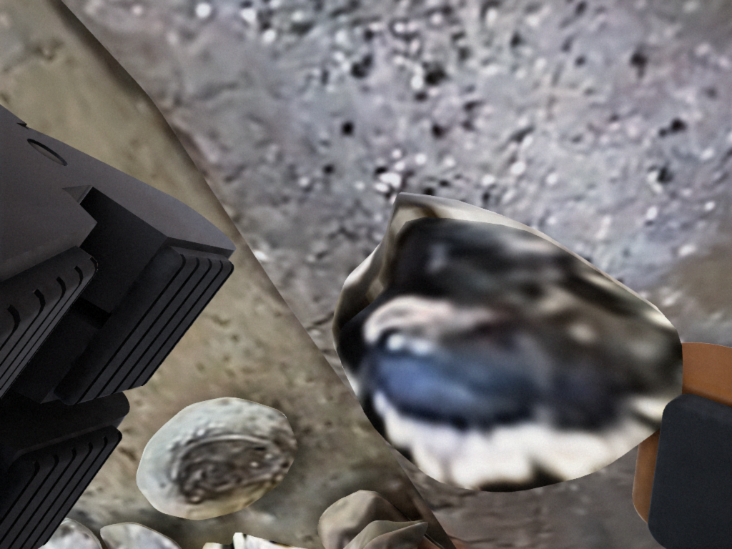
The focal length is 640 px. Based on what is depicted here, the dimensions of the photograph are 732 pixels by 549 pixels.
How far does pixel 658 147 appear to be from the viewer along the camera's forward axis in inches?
5.17

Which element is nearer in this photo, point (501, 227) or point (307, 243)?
point (501, 227)

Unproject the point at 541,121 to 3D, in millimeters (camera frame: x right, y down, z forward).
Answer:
(36, -32, 133)

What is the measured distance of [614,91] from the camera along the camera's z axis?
12.8cm

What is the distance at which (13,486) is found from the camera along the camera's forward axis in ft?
0.24

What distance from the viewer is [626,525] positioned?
0.18 meters

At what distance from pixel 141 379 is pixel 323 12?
0.08 m

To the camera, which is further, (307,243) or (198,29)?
(307,243)

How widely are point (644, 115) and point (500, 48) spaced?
0.105ft

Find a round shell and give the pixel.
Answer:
(204, 438)

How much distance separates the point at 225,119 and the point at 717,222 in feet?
0.36

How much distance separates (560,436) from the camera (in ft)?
0.30

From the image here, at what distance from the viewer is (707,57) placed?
122mm

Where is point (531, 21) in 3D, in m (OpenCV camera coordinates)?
(0.032, -0.049, 0.124)

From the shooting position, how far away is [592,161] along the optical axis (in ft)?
0.44

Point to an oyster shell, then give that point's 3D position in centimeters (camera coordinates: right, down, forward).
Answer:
[439,317], at (1.0, 0.6, 8.8)

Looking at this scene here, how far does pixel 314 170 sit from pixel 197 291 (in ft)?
0.24

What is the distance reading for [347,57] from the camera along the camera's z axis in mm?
133

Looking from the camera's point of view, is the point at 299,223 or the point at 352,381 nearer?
the point at 352,381
